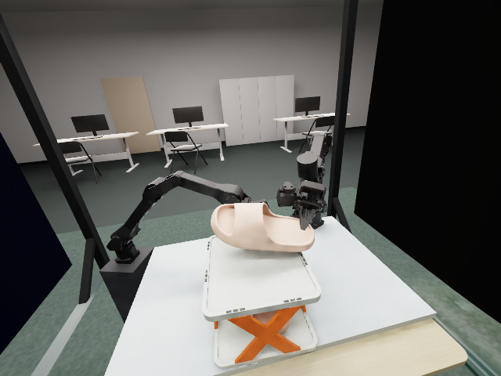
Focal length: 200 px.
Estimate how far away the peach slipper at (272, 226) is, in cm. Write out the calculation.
True size ≈ 25.5 cm
Endpoints: (210, 223), (313, 229)
Size in pixels = √((313 - 210)² + (229 - 223)²) = 103 px
Depth = focal length × true size / size in pixels = 200 × 25.5 / 103 = 49.5 cm
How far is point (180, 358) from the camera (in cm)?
47.1
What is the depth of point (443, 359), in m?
0.448
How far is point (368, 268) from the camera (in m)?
0.671
